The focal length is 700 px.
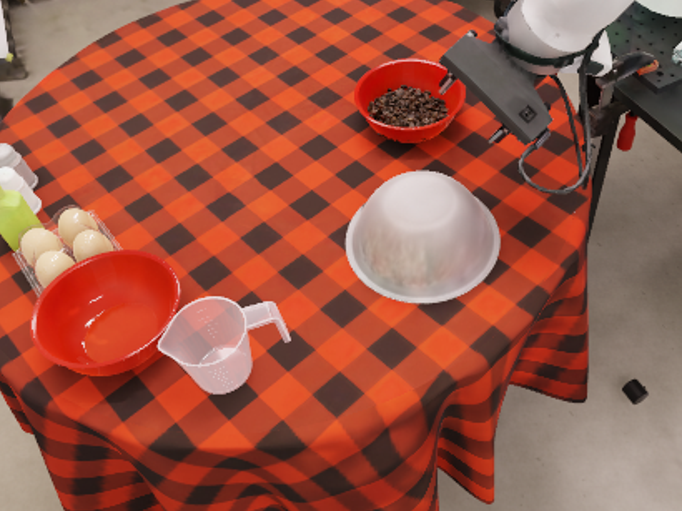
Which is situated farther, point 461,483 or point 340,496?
point 461,483

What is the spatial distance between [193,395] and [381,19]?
29.03 inches

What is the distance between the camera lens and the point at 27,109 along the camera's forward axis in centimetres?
114.8

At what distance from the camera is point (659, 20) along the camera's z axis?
1.079 metres

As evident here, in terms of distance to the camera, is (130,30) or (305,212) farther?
(130,30)

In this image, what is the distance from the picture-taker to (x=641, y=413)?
1.485 m

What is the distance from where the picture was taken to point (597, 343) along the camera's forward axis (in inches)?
62.79

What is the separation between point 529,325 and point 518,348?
4.5 cm

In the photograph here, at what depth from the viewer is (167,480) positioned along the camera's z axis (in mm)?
826

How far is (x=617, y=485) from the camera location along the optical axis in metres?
1.405

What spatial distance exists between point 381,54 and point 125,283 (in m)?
0.559

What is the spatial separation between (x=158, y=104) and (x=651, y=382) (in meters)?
1.181

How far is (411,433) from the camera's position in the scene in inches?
31.16

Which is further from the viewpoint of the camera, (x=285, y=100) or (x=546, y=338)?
(x=285, y=100)

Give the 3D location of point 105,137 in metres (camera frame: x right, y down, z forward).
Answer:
(-0.358, -0.182, 1.087)

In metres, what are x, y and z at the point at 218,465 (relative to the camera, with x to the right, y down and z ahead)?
(-0.135, 0.232, 0.814)

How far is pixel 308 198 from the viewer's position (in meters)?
0.965
